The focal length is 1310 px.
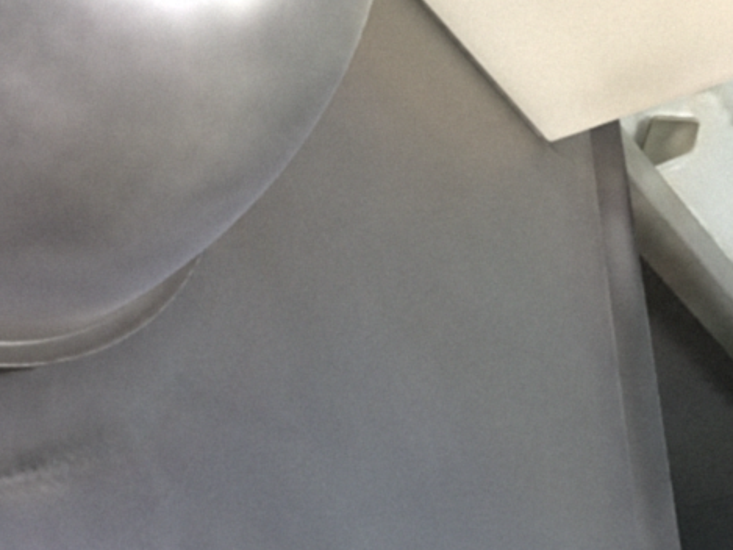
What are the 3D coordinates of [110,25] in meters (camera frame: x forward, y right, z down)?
(0.182, -0.036, -0.035)

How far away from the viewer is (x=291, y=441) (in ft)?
1.14

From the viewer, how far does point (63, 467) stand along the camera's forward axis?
27.4 centimetres

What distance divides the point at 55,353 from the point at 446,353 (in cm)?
21.8

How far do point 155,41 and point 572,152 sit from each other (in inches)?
17.87

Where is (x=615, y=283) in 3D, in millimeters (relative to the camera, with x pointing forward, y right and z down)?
(601, 114, 4)

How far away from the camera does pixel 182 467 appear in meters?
0.31

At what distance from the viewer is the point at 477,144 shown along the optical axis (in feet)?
1.72

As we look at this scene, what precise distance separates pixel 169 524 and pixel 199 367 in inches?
1.72

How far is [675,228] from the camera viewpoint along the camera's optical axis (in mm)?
809

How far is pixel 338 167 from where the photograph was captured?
420 millimetres

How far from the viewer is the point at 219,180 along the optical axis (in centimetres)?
21.7

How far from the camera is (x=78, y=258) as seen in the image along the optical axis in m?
0.21

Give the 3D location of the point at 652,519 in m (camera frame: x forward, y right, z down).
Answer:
(0.534, 0.116, 0.099)

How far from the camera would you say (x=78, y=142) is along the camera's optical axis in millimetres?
190
